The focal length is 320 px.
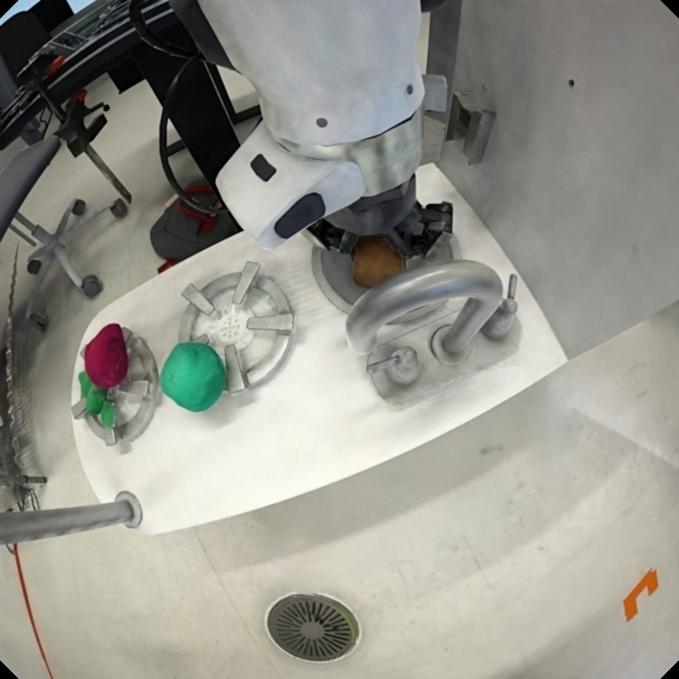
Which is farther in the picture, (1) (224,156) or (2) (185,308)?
(1) (224,156)

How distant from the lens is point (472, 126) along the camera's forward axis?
0.241 metres

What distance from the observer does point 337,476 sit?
0.899ft

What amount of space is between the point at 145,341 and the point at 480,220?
42.6 centimetres

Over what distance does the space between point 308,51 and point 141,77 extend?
79.7cm

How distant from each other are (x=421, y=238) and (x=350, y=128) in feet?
0.615

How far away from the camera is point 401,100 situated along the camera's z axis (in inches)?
4.49

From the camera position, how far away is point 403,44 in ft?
0.277

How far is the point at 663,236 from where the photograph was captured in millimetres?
125

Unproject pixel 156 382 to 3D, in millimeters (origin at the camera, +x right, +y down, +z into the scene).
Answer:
(-202, 48, 314)

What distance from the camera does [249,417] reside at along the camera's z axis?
11.75 inches

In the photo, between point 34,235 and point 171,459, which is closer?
point 171,459

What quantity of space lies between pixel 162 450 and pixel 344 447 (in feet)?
0.642

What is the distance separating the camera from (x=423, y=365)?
0.922 feet

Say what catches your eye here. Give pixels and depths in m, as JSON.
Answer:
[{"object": "tap knob", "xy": [492, 329], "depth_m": 0.267}, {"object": "pink plush beet", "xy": [98, 370], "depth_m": 0.259}, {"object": "tap spout", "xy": [434, 275], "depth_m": 0.143}]

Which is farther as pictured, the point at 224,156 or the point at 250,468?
the point at 224,156

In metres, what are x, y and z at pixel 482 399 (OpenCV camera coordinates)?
(0.136, 0.057, 0.281)

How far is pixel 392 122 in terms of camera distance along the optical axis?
0.121 meters
